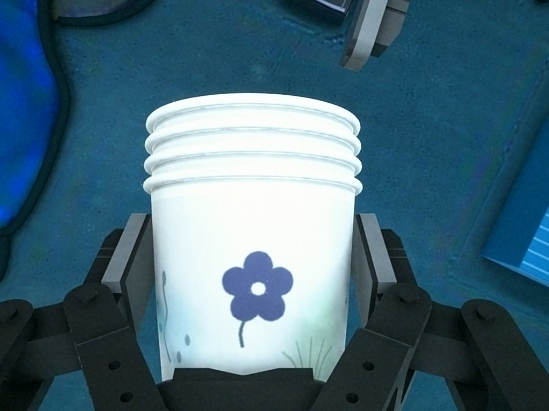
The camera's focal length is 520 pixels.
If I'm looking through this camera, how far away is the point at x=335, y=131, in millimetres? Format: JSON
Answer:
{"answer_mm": 147}
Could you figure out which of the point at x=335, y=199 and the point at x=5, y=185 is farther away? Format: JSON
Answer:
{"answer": "point at x=5, y=185"}
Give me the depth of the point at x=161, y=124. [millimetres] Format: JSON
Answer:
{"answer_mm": 155}
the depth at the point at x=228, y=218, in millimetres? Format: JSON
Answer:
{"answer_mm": 138}
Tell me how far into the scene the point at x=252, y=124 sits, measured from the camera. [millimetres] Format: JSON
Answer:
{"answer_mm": 138}
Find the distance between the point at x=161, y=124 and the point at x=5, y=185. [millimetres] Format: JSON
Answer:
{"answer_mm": 252}
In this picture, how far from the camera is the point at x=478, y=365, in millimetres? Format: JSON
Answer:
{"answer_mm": 119}
